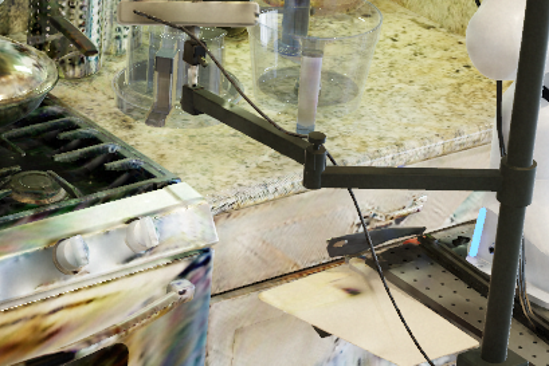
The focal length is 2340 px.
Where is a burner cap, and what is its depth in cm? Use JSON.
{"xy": [36, 181], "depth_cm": 327.5}
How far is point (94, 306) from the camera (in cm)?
313.6
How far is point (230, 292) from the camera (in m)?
3.40
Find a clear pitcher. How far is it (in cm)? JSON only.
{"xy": [329, 40], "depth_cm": 344.0}
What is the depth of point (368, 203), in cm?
347.4
